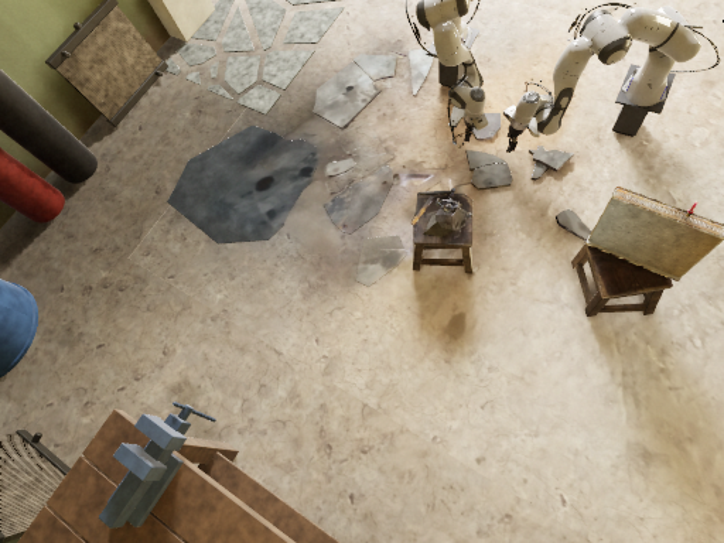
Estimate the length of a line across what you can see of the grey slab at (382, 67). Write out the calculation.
True size ≈ 21.2 cm
Edges: (360, 66), (395, 68)
Size in pixels = √((395 - 360)² + (68 - 66)²) = 35 px
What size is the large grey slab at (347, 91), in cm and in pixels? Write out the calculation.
True size ≈ 38.3 cm
Edges: (322, 117), (366, 73)
Size in pixels = √((366 - 322)² + (117 - 73)²) = 62 px
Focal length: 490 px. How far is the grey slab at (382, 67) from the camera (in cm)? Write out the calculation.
Distance from the camera = focal length · true size / size in pixels = 490 · 21.2 / 35 = 296.8 cm
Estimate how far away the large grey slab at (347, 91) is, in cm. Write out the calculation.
Distance from the camera = focal length · true size / size in pixels = 490 · 38.3 / 62 = 302.7 cm
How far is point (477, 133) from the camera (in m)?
2.609
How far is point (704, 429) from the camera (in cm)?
193.4
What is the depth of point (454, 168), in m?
2.571
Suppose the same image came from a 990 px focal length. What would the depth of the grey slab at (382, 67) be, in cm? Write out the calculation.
Distance from the camera = focal length · true size / size in pixels = 990 · 21.2 / 35 = 599.7 cm
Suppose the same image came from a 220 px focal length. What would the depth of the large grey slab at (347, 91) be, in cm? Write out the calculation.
Distance from the camera = focal length · true size / size in pixels = 220 · 38.3 / 62 = 135.9 cm
